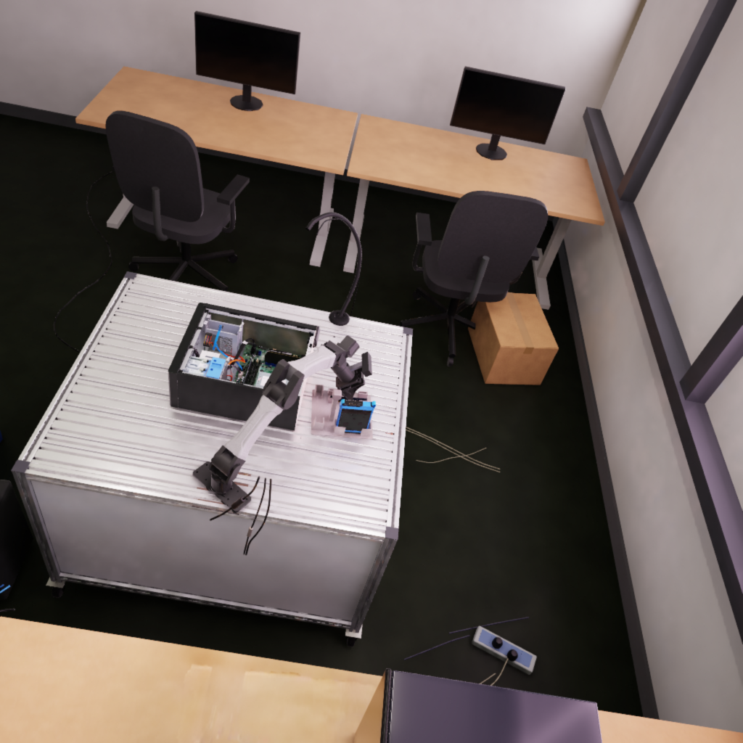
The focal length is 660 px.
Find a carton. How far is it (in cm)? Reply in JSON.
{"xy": [515, 332], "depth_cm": 364.4}
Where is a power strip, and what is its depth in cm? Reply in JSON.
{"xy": [517, 654], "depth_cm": 263.2}
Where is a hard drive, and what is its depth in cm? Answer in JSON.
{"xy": [350, 413], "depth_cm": 222.6}
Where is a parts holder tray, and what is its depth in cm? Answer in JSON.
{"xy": [323, 417], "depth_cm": 228.9}
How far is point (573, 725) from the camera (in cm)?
136.9
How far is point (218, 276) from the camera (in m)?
4.029
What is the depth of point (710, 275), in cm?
272.9
